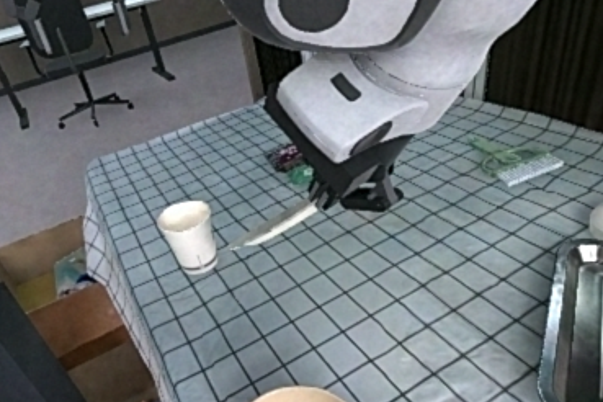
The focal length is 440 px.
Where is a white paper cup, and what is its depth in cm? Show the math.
Position in the image: (192, 249)
Edges: (181, 202), (192, 274)
Size in the image = sqrt((192 - 181)**2 + (274 - 202)**2) = 73 px
True size ~ 10.2 cm
Distance from the camera = focal length * true size / size in the image = 440 * 10.2 / 73 = 61.5 cm
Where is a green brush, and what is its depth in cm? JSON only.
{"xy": [540, 164], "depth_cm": 66.6}
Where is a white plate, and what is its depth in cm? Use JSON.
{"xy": [306, 209], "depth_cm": 46.3}
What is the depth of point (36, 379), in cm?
66.7
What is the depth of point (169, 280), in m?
0.619
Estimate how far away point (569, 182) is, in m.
0.631
